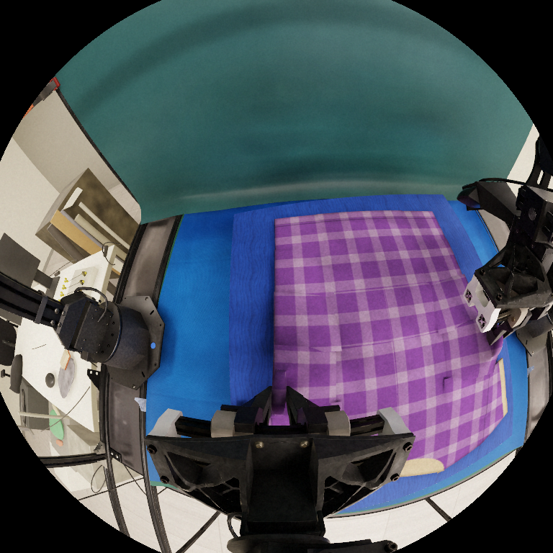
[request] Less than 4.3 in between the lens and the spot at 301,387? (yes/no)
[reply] no
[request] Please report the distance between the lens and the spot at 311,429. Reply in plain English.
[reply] It's about 3.5 in away.
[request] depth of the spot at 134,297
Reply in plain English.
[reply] The depth is 15.5 in.
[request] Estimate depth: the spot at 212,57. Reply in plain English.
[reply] Estimated at 7.9 in.
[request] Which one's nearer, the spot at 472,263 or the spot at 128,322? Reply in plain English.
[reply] Looks like the spot at 472,263.
